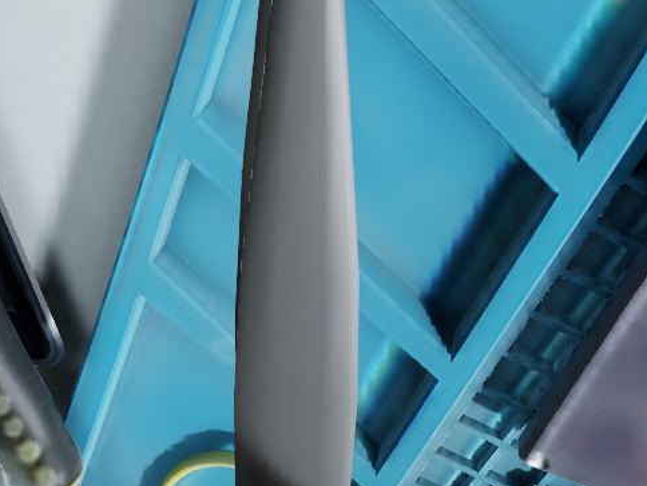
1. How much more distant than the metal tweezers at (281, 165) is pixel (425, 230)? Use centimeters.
7.5 centimetres.
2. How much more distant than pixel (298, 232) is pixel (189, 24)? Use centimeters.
5.7 centimetres.
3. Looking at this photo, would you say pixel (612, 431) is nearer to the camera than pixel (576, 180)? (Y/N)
N.
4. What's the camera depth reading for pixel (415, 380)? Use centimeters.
16.0 centimetres.
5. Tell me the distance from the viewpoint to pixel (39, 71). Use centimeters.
14.7 centimetres.
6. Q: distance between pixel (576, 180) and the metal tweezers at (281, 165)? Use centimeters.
6.7 centimetres.
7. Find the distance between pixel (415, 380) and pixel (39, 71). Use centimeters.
6.4 centimetres.
